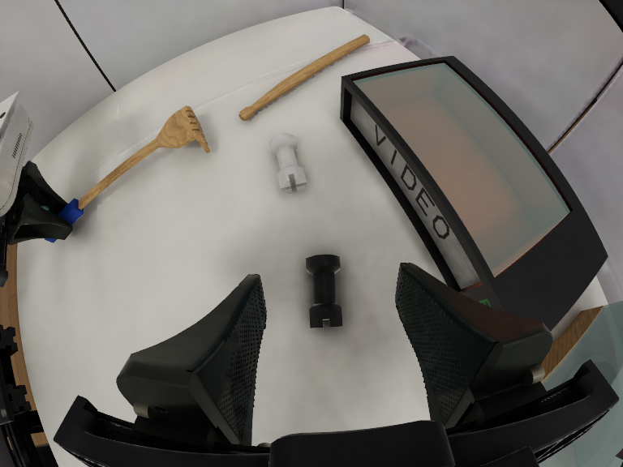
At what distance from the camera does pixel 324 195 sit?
0.21m

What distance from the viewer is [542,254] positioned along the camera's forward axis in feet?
0.42

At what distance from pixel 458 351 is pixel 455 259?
0.12 meters

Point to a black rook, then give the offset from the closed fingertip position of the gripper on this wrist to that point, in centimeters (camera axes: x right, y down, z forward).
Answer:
(326, 275), offset (0.0, 0.3, 4.9)

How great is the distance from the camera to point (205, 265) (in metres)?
0.19

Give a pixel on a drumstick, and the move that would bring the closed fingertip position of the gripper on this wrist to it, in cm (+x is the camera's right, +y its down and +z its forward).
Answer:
[267, 98], offset (-5.2, -15.5, 12.2)

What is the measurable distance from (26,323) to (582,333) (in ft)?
1.79

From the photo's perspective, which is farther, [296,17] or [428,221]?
[296,17]

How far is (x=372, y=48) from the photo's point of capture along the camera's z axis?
0.28 meters

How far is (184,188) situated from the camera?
0.22m

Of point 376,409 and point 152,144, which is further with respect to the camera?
point 152,144

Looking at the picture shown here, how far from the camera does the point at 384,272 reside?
18.4 cm

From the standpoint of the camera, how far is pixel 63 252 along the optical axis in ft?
0.68

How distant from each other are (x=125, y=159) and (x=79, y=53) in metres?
0.20

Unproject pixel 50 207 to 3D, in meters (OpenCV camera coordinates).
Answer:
(-0.264, -0.027, 0.182)

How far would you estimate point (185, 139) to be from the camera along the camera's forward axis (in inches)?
7.65

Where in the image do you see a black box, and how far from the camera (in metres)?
(466,218), 0.145 metres

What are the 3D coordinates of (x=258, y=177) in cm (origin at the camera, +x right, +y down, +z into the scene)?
(-4.4, -4.6, 21.8)

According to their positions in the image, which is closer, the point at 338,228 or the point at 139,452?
the point at 139,452

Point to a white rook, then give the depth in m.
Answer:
[286, 162], 0.200 m

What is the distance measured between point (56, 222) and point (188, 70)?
25.1cm
